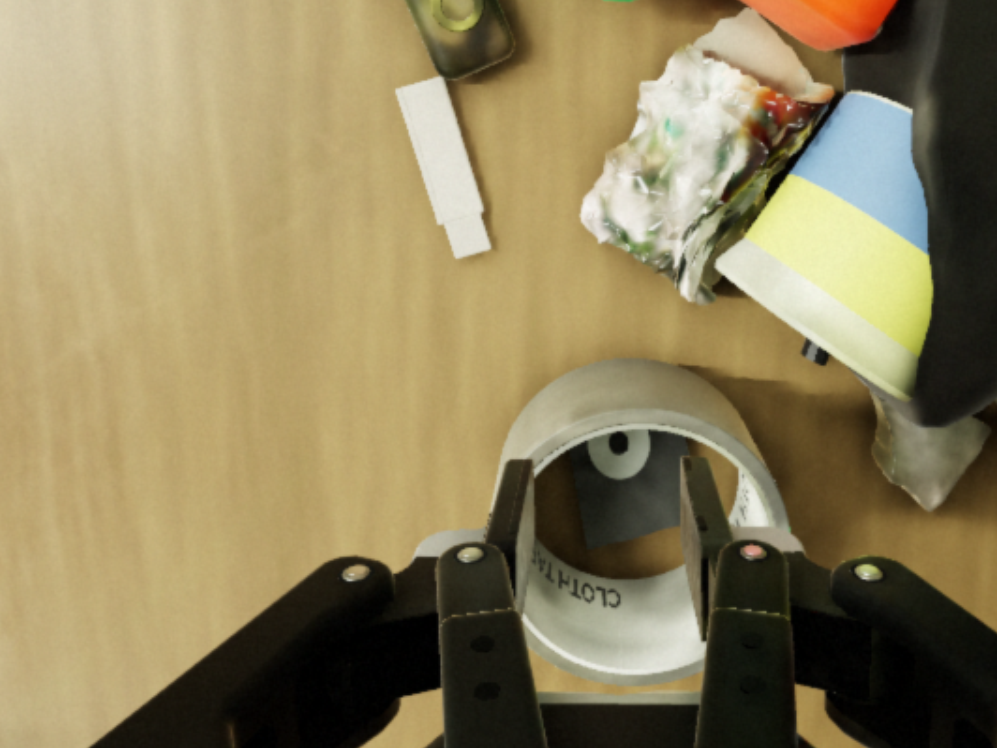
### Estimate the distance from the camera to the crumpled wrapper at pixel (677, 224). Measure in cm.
Somewhere near 24.6 cm.

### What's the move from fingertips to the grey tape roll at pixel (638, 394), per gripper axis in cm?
1.0 cm to the right, 0.6 cm up and 5.3 cm forward, gripper frame.

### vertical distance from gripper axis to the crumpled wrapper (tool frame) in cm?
It's 5.3 cm up.

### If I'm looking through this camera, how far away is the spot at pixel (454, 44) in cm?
About 24.6 cm from the camera.

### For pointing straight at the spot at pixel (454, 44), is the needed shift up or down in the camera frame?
Looks like up.

